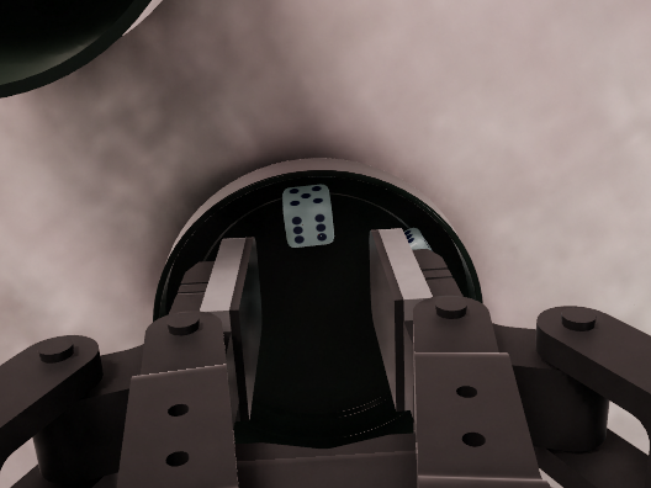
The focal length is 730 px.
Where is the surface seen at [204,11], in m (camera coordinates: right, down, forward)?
(-0.028, -0.054, 0.168)

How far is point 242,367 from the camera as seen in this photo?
0.416 feet

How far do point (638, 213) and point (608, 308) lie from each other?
2.8cm

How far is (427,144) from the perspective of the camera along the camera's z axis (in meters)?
0.18

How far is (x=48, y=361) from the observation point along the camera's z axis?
10.7 cm

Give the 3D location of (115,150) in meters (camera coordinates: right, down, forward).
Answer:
(-0.052, -0.023, 0.179)

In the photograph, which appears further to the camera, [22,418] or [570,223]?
[570,223]

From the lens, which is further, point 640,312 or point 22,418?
point 640,312

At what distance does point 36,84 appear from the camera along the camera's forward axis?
0.11 meters

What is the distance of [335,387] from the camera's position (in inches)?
7.96

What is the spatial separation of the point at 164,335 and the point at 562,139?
117 mm

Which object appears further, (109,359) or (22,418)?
(109,359)

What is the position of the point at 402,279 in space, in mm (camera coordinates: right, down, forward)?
(14, 6, 131)

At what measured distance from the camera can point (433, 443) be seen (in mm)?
78

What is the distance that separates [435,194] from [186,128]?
0.212 ft

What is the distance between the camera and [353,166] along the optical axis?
17.4cm

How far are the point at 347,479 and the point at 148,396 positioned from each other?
0.085 ft

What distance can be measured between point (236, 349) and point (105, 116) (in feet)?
0.26

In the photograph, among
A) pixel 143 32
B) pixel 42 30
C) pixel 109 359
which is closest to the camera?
pixel 109 359

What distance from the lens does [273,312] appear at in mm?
193

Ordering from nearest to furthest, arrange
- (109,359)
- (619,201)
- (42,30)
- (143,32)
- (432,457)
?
(432,457)
(109,359)
(42,30)
(143,32)
(619,201)

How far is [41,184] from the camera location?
0.18 metres

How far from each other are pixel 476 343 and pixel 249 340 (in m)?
0.05
